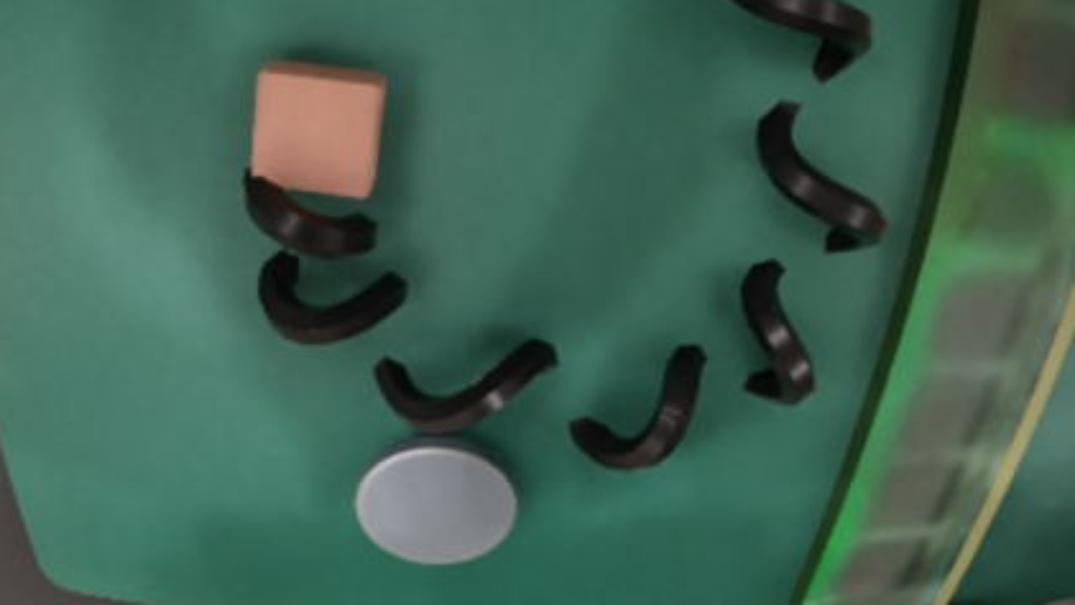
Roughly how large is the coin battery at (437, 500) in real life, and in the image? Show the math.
Real span ≈ 2.0 cm
Endpoints: (354, 500), (515, 500)
Span in pixels = 515 − 354 = 161 px
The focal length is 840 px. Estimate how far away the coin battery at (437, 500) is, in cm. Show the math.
Depth = focal length × real span ÷ span in pixels = 840 × 2.0 ÷ 161 = 10.4 cm
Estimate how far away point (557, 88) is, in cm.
8.1
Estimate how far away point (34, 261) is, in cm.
8.9
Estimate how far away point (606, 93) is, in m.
0.081
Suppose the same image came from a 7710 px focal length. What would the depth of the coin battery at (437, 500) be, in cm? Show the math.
Depth = focal length × real span ÷ span in pixels = 7710 × 2.0 ÷ 161 = 95.8 cm
